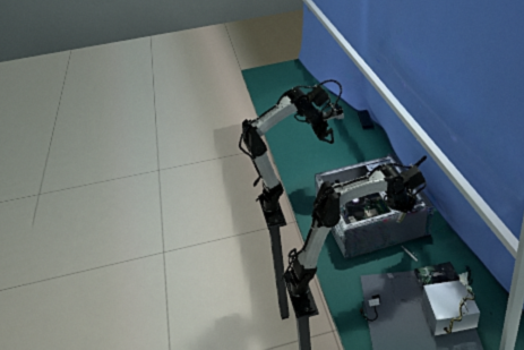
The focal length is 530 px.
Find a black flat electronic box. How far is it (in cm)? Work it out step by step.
Position in the image: (451, 271)
Edge pixels: (417, 278), (454, 269)
Apparent size = sqrt((454 - 417)**2 + (278 - 269)**2) = 38 px
Actual size ~ 14.9 cm
Depth = focal length * actual size / apparent size = 530 * 14.9 / 38 = 207.8 cm
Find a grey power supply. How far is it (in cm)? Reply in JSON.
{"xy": [437, 312], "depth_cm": 176.3}
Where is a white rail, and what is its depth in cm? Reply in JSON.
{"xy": [475, 199], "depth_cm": 166.5}
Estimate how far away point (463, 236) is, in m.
2.12
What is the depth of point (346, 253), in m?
2.07
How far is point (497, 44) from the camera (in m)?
1.65
